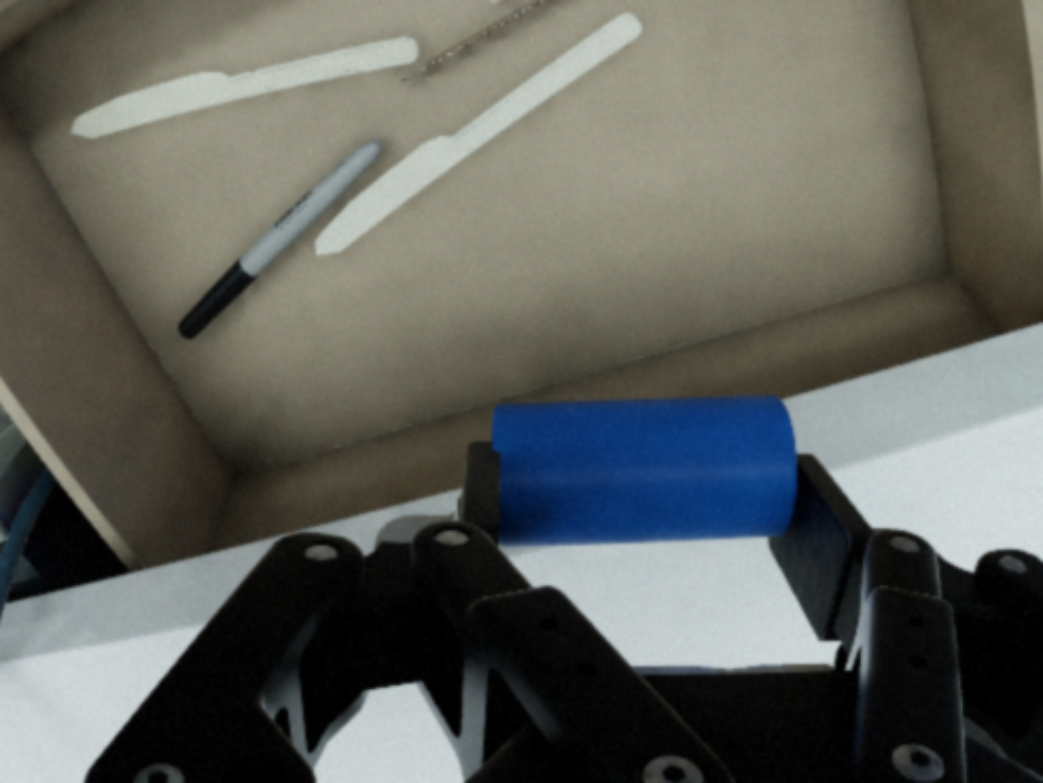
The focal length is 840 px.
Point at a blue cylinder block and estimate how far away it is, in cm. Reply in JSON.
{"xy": [700, 486], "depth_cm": 15.2}
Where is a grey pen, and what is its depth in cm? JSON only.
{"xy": [329, 187], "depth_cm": 34.4}
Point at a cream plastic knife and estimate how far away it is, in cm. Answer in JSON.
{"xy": [624, 26], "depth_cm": 30.5}
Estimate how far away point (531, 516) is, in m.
0.16
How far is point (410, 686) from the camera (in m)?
0.28
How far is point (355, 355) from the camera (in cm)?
40.6
